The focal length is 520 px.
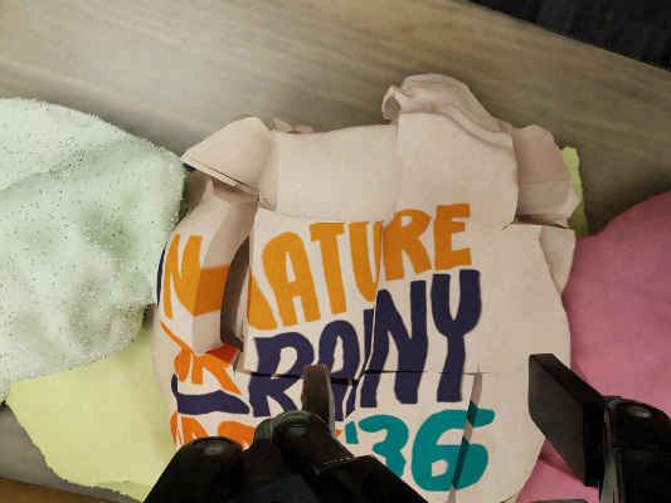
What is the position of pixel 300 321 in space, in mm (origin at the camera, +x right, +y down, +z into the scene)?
(-16, 31, 226)

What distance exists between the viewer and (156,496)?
0.094 metres

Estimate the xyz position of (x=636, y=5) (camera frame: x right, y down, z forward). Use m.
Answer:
(0.553, -0.453, 0.966)

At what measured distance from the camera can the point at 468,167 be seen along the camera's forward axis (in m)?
0.240

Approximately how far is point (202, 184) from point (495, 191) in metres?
0.150

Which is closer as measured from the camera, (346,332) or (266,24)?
(346,332)

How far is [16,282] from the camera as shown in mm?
229

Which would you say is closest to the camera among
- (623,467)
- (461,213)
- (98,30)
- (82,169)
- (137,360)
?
(623,467)

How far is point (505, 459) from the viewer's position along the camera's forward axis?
10.83 inches

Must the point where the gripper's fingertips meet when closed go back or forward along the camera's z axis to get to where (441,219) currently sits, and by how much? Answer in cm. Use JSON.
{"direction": "forward", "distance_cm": 8.2}

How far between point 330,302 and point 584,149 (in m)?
0.190

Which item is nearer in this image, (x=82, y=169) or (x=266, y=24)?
(x=82, y=169)

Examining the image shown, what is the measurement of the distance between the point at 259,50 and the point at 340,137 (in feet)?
0.325

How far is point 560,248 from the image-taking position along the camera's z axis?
0.261m

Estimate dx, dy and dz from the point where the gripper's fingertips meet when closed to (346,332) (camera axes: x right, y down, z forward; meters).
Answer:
(-0.024, -0.005, 0.066)

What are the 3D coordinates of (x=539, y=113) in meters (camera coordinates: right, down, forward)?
(0.119, -0.081, 0.305)

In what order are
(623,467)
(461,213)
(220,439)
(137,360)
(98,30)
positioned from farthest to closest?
(137,360)
(98,30)
(461,213)
(220,439)
(623,467)

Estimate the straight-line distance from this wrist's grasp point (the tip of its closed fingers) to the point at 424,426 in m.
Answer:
0.104

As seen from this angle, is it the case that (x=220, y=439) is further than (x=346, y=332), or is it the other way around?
(x=346, y=332)

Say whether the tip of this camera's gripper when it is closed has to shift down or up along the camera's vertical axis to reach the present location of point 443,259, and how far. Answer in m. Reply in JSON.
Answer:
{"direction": "up", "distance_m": 0.038}

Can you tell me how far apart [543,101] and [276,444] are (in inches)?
10.53

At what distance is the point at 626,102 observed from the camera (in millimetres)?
306

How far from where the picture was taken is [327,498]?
0.301ft

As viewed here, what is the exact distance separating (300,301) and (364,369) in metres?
0.047

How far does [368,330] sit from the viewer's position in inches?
9.36

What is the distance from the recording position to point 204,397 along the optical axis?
0.829 feet

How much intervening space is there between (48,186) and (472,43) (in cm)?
23.4
